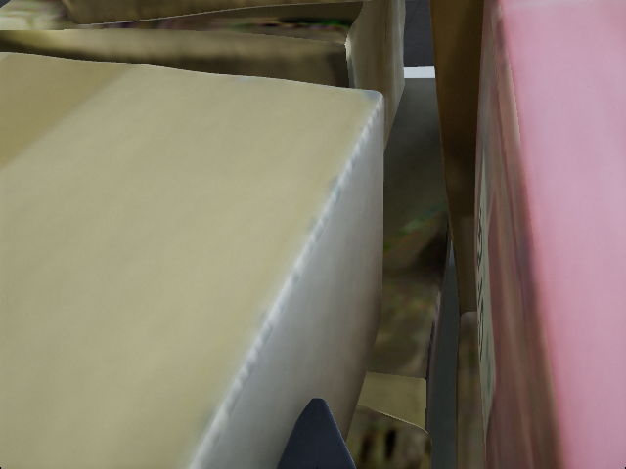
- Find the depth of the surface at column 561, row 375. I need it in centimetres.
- 5.1 centimetres.
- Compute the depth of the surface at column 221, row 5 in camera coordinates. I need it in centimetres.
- 17.9 centimetres.
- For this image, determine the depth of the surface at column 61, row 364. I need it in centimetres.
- 8.8 centimetres.
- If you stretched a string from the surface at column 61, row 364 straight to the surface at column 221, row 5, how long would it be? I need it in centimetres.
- 13.4 centimetres.
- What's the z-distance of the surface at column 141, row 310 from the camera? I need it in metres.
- 0.096 metres.
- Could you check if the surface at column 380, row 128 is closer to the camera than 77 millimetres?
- No.
